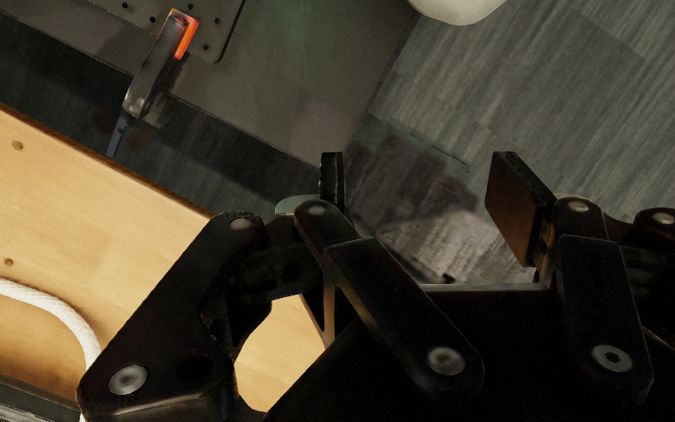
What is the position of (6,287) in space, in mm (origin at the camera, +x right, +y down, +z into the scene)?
(-359, 83, 529)

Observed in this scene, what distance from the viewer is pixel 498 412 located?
0.238ft

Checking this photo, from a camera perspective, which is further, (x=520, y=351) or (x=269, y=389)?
(x=269, y=389)

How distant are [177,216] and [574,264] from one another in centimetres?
49.4

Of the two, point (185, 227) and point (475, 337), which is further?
point (185, 227)

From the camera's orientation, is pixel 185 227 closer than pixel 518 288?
No

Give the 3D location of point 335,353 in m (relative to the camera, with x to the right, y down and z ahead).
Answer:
(0.000, 0.024, 0.084)

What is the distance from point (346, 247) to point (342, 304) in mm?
13

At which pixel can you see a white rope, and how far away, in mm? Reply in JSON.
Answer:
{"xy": [69, 314], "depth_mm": 540}

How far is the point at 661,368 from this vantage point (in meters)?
0.081

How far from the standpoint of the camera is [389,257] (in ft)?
0.317

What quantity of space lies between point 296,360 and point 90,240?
274 millimetres

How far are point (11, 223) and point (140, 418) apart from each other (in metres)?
0.556

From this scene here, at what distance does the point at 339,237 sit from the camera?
110mm

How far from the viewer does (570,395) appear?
75mm

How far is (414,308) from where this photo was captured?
83 mm

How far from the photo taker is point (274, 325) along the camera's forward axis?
58.0 centimetres

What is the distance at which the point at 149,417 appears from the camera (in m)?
0.073
